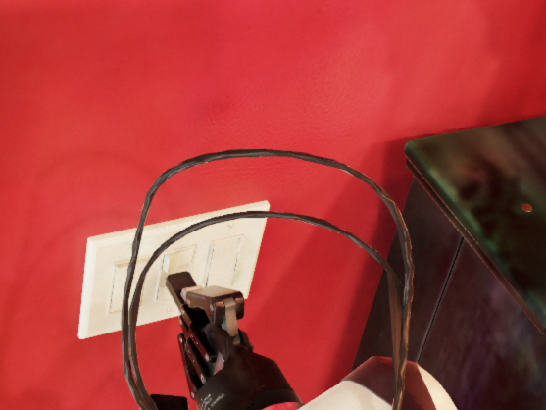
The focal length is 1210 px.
the spot at column 32, row 341 distance from the light switch at column 172, row 263	0.141 metres
depth to the light switch at column 172, row 263	1.052 metres
the spot at column 470, row 357 distance to camera	1.057 metres
camera depth of the spot at column 32, row 341	1.057 metres
direct distance the spot at column 64, row 128–the spot at column 47, row 255	0.133 metres
the spot at column 361, row 42 distance from lens	0.994 metres
